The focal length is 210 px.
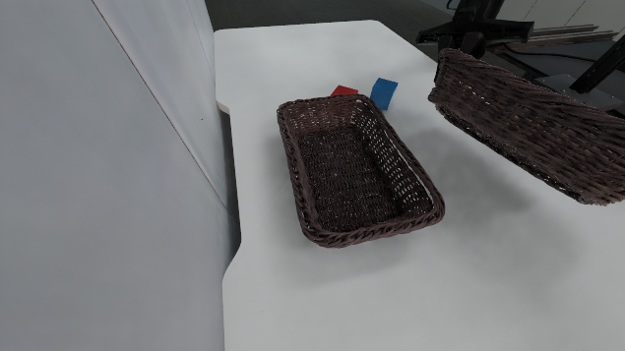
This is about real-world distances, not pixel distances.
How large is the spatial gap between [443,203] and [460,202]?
0.400ft

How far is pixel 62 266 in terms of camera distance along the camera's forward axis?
0.09 m

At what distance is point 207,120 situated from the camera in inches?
15.70

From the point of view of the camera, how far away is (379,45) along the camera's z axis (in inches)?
30.15

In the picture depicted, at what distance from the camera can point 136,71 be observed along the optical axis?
0.18m

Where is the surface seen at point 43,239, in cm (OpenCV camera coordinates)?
(-10.4, 2.5, 8.2)

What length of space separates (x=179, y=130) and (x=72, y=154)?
0.16 metres

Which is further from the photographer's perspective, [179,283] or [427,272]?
[427,272]

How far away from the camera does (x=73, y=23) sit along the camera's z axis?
0.410ft

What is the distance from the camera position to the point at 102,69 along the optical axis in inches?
5.56

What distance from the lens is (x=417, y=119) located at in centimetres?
50.1

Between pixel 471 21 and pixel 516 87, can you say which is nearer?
pixel 516 87

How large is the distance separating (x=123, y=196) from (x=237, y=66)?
0.62 metres

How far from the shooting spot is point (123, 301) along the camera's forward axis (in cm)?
11.2

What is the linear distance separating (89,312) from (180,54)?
0.35 metres

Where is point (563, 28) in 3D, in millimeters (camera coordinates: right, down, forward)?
(954, -560, 793)

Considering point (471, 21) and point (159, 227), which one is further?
point (471, 21)
